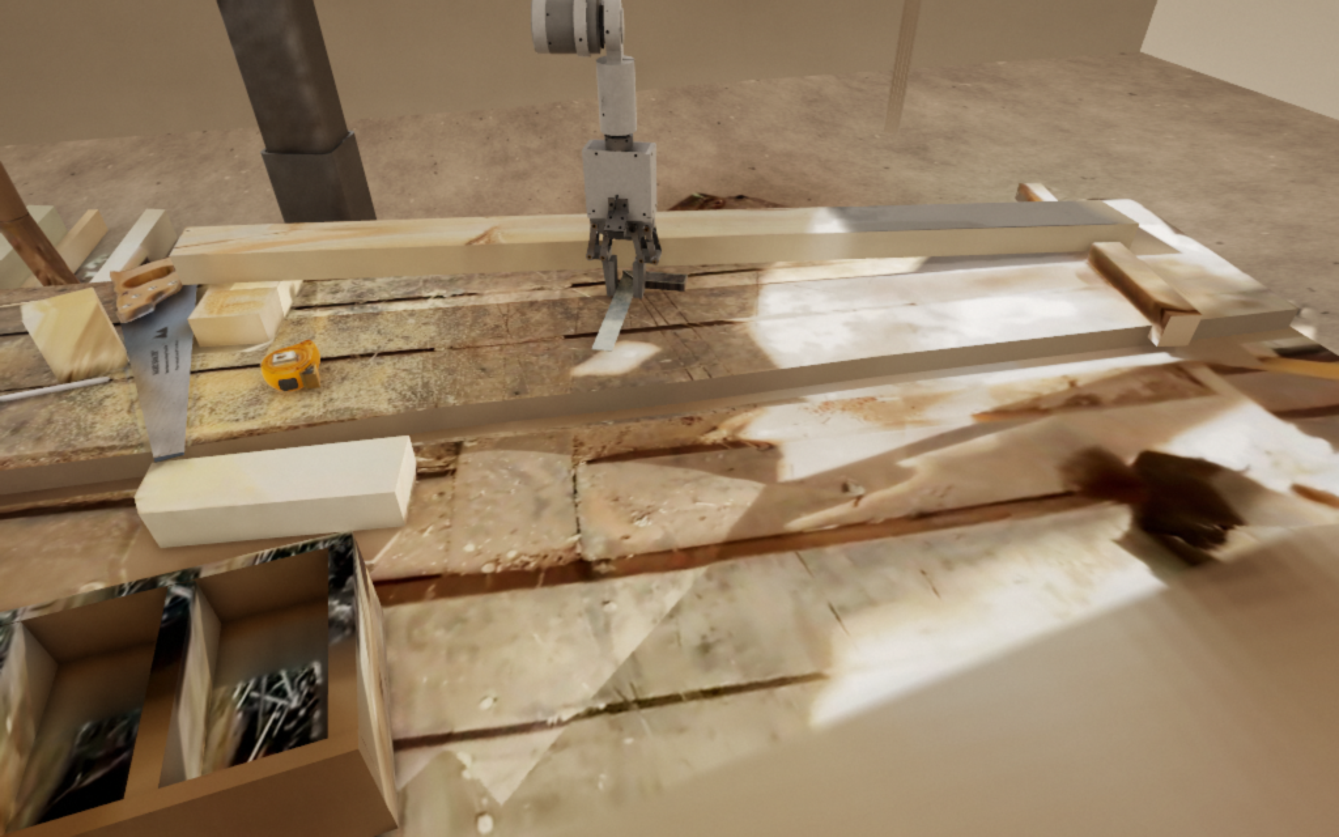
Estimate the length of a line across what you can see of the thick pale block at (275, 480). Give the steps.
True size ≈ 10.2 cm
Endpoints: (273, 450), (281, 537)
Size in the image = √((281 - 273)² + (537 - 450)²) = 87 px
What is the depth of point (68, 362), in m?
0.995
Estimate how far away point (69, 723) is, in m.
0.602
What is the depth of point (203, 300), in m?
1.082
